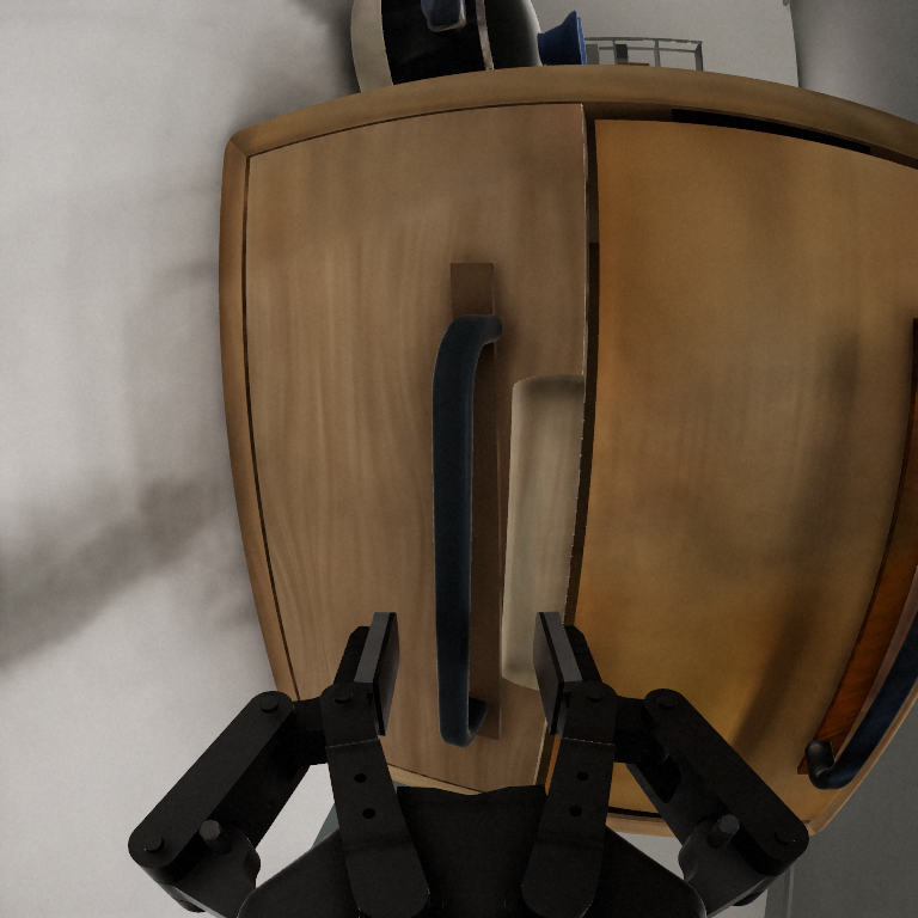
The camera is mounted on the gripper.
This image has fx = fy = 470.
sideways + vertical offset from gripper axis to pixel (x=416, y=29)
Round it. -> 0.03 meters left, then 0.30 meters up.
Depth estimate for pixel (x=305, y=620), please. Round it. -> Approx. 0.21 meters.
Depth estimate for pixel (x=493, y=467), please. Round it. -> Approx. 0.16 meters.
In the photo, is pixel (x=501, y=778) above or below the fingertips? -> Below.
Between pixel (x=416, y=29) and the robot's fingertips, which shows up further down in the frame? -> The robot's fingertips.
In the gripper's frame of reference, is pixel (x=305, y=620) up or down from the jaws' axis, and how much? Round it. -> 0.04 meters down.
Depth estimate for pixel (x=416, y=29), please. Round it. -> Approx. 0.20 meters.
